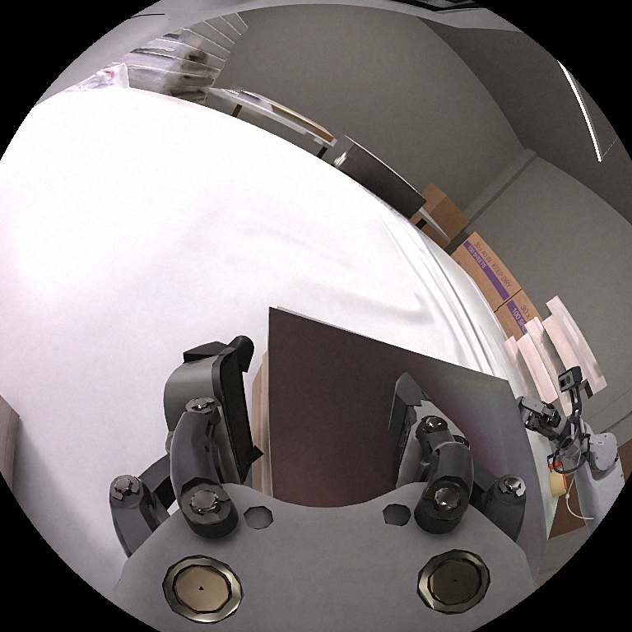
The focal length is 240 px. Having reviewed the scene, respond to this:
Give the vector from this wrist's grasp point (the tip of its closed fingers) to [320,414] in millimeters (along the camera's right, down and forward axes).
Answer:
(-2, 12, -5)

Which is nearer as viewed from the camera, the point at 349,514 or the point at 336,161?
the point at 349,514

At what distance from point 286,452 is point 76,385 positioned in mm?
114

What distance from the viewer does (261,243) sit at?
0.772 feet

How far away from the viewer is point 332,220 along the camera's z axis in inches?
15.16

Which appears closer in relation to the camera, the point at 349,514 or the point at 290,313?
the point at 349,514

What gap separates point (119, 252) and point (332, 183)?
1.813 feet

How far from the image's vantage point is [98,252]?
12.2 cm

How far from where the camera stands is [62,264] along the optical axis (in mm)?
98

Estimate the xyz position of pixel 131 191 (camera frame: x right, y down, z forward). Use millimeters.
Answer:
(-185, -125, 170)

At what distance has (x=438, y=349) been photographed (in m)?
0.33

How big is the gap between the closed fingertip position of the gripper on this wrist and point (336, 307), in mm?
133

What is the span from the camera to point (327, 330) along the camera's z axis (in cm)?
15.3

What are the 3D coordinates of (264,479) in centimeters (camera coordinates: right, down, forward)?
(-2.5, 7.9, 9.7)

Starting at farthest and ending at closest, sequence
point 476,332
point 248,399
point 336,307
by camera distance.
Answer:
point 476,332
point 336,307
point 248,399

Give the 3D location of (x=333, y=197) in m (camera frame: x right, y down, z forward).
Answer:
(0.038, -0.256, 0.483)

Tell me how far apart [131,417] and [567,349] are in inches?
37.83

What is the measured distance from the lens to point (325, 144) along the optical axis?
1.30 metres

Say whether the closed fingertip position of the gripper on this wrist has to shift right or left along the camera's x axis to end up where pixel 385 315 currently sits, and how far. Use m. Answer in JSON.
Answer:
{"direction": "right", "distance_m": 0.082}

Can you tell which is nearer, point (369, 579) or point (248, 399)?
point (369, 579)

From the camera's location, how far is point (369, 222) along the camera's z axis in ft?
1.70

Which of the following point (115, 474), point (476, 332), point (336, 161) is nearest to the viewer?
point (115, 474)

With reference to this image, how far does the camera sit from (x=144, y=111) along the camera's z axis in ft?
0.97

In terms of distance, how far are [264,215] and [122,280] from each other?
0.19 metres

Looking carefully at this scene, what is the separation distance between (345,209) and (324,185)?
99mm

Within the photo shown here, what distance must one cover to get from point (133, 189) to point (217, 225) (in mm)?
105

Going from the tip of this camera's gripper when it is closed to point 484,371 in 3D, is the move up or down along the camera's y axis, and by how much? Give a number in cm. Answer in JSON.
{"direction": "down", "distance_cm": 8.2}
